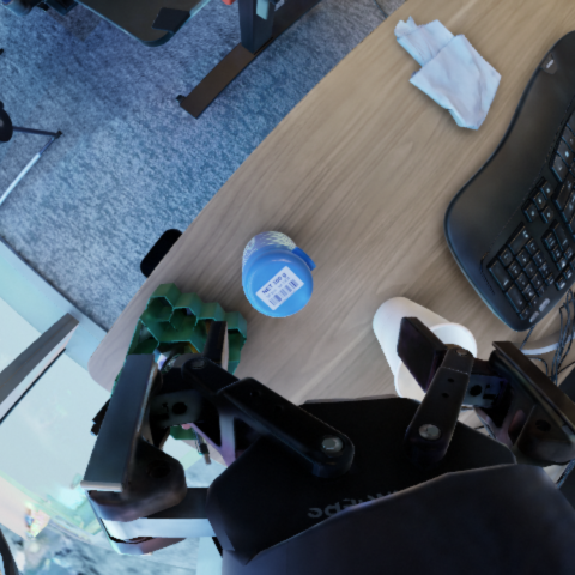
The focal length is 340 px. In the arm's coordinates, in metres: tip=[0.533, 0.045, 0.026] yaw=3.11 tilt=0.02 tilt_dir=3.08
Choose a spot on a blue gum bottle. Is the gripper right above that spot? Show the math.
Blue gum bottle: pixel (289, 274)
Going straight down, the gripper lands at: (293, 279)
Error right in the picture ≈ -0.003 m
Error up in the picture ≈ 0.004 m
Picture right, in the arm's axes = (cos(yaw), sin(yaw)) = (cos(3.11), sin(3.11)) = (-1.000, 0.032)
Picture up, in the arm's axes = (-sin(yaw), cos(yaw)) = (-0.032, -1.000)
Move = error right * picture right + error up * picture up = -0.003 * (-1.000, 0.032) + 0.004 * (-0.032, -1.000) = (0.003, -0.004) m
Goal = tip + move = (0.533, 0.045) + (0.003, -0.004) = (0.536, 0.041) m
Distance to move = sqrt(0.003^2 + (-0.004)^2) = 0.005 m
Lined up (within 0.02 m)? 0.005 < 0.02, so yes
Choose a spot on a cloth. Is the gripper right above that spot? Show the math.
Cloth: pixel (474, 91)
Going straight down, the gripper lands at: (293, 279)
Error right in the picture ≈ 0.218 m
Error up in the picture ≈ 0.190 m
Picture right, in the arm's axes = (cos(yaw), sin(yaw)) = (cos(3.11), sin(3.11)) = (-1.000, 0.032)
Picture up, in the arm's axes = (-sin(yaw), cos(yaw)) = (-0.032, -1.000)
Move = error right * picture right + error up * picture up = 0.218 * (-1.000, 0.032) + 0.190 * (-0.032, -1.000) = (-0.224, -0.183) m
Goal = tip + move = (0.533, 0.045) + (-0.224, -0.183) = (0.309, -0.138) m
Distance to move = sqrt((-0.224)^2 + (-0.183)^2) = 0.289 m
Lined up (within 0.02 m)? 0.289 >= 0.02, so no
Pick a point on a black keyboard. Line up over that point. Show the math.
Black keyboard: pixel (550, 211)
Going straight down, the gripper lands at: (293, 279)
Error right in the picture ≈ 0.328 m
Error up in the picture ≈ 0.066 m
Picture right, in the arm's axes = (cos(yaw), sin(yaw)) = (cos(3.11), sin(3.11)) = (-1.000, 0.032)
Picture up, in the arm's axes = (-sin(yaw), cos(yaw)) = (-0.032, -1.000)
Move = error right * picture right + error up * picture up = 0.328 * (-1.000, 0.032) + 0.066 * (-0.032, -1.000) = (-0.330, -0.056) m
Goal = tip + move = (0.533, 0.045) + (-0.330, -0.056) = (0.203, -0.011) m
Distance to move = sqrt((-0.330)^2 + (-0.056)^2) = 0.335 m
Lined up already (within 0.02 m)? 0.335 >= 0.02, so no
